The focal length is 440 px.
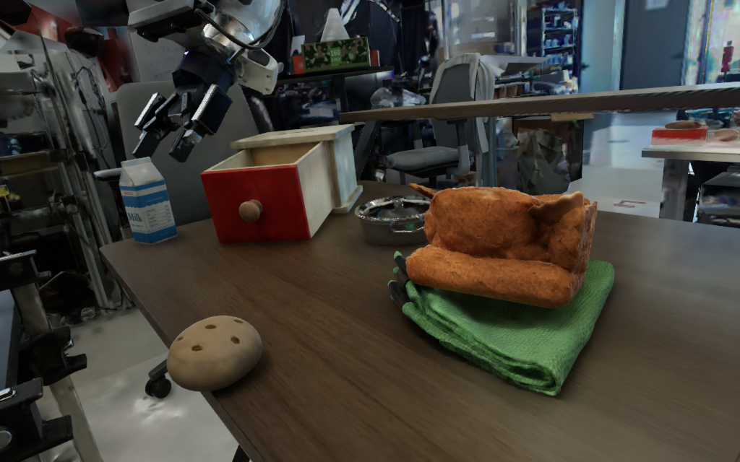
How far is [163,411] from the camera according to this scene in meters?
1.345

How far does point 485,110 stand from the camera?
20.60 inches

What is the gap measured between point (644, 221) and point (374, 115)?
399mm

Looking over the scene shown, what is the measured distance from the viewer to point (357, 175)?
822mm

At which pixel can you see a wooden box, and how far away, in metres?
(297,164), 0.474 metres

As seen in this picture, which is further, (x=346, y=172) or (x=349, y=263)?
(x=346, y=172)

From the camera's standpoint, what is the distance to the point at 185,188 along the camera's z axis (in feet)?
5.084

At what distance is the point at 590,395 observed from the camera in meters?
0.216

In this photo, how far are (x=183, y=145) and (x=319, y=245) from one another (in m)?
0.225

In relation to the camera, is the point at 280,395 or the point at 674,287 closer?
the point at 280,395

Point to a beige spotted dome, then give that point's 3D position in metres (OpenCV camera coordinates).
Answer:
(218, 356), at (-0.084, 0.070, 0.242)

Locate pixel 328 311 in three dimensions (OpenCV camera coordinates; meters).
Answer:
(-0.031, 0.061, 0.330)

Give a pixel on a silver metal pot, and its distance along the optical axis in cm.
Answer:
(411,235), 44.7 cm

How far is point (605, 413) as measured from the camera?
0.669 ft

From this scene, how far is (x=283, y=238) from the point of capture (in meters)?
0.504

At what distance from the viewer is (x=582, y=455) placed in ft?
0.600

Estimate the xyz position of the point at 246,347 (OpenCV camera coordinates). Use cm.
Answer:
(-7.2, 6.8, 25.4)

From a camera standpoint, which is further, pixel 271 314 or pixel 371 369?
pixel 271 314

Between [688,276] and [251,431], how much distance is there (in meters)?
0.321

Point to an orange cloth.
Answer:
[474,229]

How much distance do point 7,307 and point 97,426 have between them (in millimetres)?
1171
